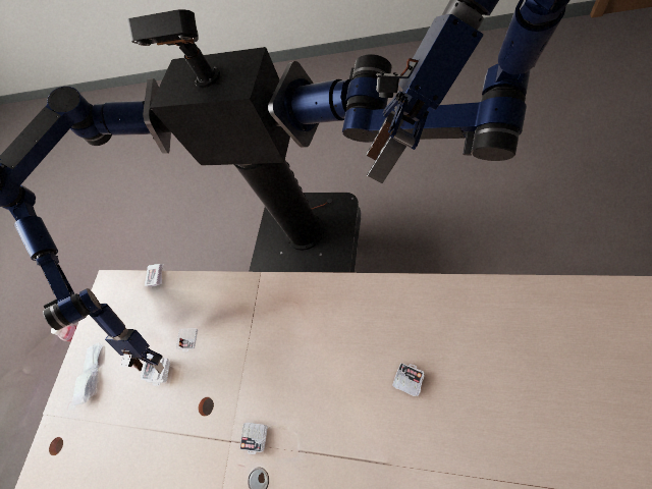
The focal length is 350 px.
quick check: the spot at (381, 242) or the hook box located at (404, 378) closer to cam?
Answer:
Looks like the hook box located at (404, 378).
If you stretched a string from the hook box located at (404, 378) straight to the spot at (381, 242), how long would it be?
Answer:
roughly 1.10 meters
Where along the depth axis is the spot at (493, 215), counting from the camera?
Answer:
Approximately 1.88 meters.
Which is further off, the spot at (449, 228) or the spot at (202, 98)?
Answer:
The spot at (449, 228), it's more distant.
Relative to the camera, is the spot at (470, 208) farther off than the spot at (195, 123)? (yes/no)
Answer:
yes
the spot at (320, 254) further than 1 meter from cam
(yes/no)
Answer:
yes
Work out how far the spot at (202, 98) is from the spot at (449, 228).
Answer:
Roughly 1.46 meters.
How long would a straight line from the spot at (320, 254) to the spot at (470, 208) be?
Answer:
Estimated: 0.93 meters.
